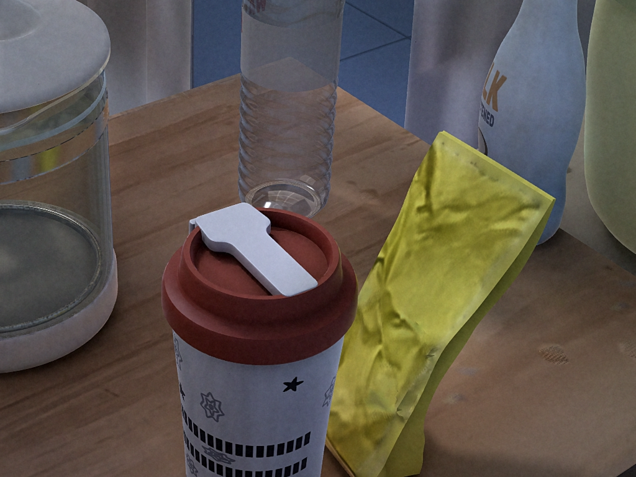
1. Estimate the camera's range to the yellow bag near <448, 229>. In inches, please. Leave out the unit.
26.4
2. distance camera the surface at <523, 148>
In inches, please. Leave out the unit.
33.1
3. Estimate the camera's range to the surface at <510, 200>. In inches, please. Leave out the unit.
25.6
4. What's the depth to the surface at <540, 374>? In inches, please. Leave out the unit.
31.0
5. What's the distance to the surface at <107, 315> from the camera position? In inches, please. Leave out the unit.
31.5
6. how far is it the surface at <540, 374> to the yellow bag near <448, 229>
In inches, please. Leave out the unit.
6.4
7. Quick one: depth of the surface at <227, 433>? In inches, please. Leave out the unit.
22.8
